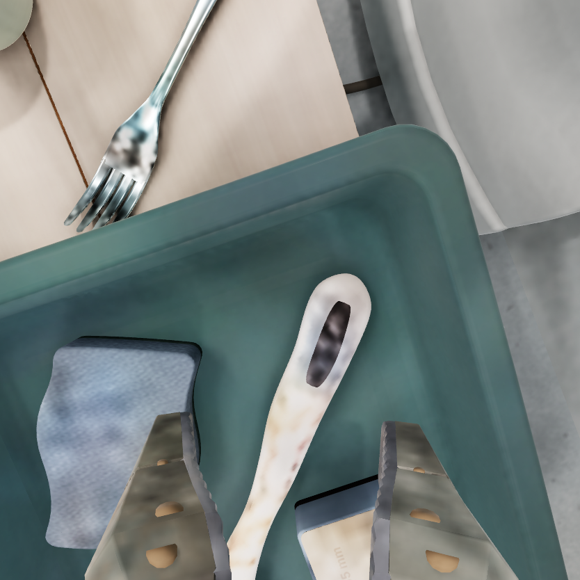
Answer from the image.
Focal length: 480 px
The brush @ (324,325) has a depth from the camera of 245 millimeters.
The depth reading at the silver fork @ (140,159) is 247 millimeters.
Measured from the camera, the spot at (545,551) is 210 millimeters away.
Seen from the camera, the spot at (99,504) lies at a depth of 237 millimeters.
